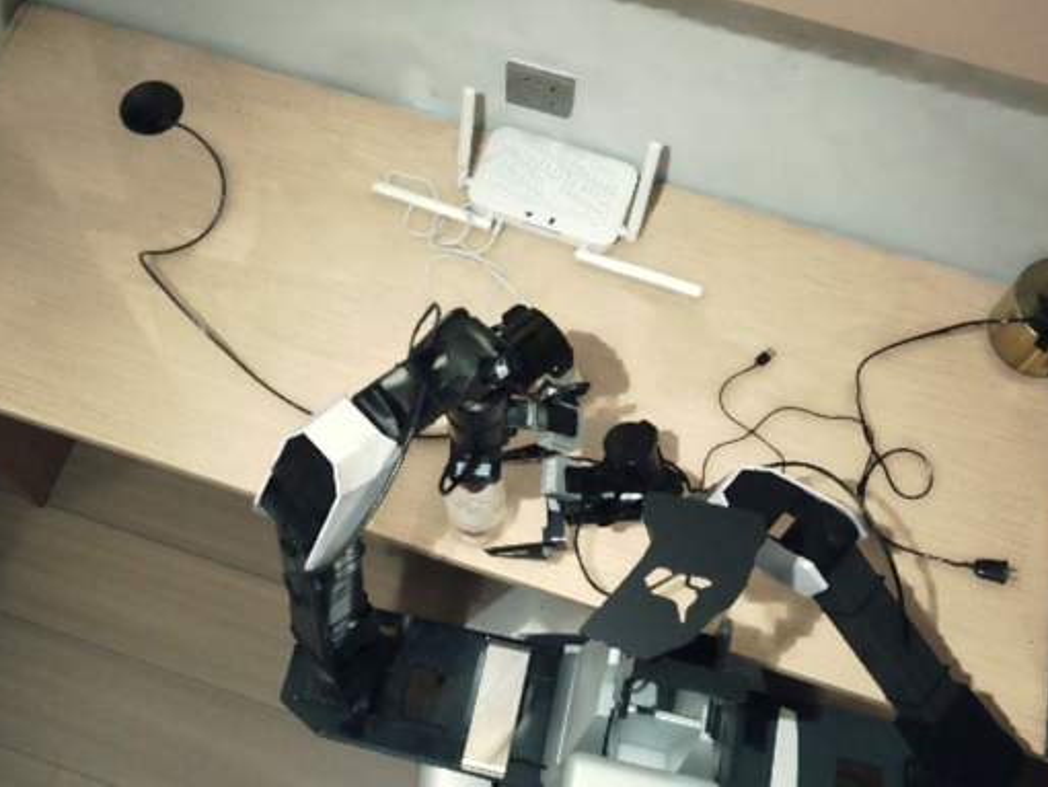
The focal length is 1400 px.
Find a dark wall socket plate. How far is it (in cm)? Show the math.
Pixel: (539, 87)
Edges: (505, 79), (573, 98)
Size in pixels = √((573 − 505)² + (98 − 79)²) = 71 px
True size ≈ 8.7 cm
Depth = focal length × true size ÷ size in pixels = 1400 × 8.7 ÷ 71 = 171.5 cm
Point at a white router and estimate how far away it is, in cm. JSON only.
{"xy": [576, 198], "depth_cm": 177.4}
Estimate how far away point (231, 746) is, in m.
2.254
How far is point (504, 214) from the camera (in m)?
1.771
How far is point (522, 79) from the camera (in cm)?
169.3
